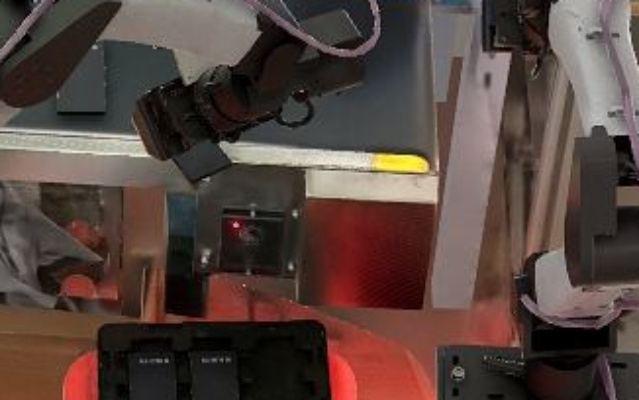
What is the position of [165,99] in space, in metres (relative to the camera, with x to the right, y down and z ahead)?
(-0.137, -0.090, 3.201)

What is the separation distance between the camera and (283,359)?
345.4cm

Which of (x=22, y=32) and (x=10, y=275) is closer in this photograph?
(x=22, y=32)

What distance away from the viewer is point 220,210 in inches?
133.00

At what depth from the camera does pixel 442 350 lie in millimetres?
3188

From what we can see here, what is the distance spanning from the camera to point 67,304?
3.749 m

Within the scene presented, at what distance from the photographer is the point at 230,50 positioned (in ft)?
9.956

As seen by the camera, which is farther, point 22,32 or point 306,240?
point 306,240

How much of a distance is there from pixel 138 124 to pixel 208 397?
0.309 m

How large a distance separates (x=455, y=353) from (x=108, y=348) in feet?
1.375

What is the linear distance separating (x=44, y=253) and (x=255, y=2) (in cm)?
85.4

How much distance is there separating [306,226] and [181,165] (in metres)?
0.131

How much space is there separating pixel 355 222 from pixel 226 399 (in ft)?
0.733

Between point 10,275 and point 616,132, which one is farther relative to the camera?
point 10,275

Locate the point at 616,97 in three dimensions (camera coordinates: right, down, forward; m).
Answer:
(0.234, -0.081, 2.830)

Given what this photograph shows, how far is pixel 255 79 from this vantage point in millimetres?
3090

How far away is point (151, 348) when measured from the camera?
3.453 metres

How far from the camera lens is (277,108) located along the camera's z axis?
3125 mm

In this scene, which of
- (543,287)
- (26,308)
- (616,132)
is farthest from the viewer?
(26,308)

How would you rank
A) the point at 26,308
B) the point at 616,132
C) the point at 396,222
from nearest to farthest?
the point at 616,132 → the point at 396,222 → the point at 26,308

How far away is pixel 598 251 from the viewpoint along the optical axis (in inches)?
110.26

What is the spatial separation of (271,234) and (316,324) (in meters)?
0.121

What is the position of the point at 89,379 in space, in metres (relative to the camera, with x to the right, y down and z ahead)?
(-0.220, 0.172, 3.448)
